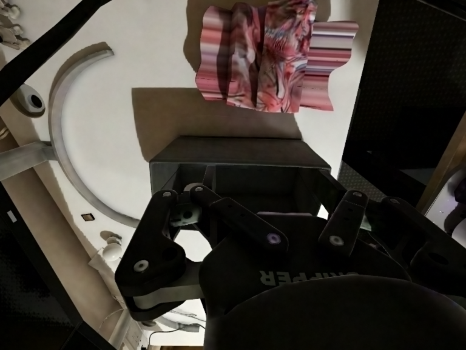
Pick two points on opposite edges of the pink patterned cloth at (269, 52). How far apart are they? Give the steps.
True span ≈ 21.7 cm
Edge pixels: (200, 44), (346, 62)
Span in the image = sqrt((346 - 200)^2 + (62 - 44)^2) = 147 px
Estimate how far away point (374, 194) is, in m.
1.383
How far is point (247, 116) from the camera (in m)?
0.372
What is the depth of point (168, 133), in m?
0.393
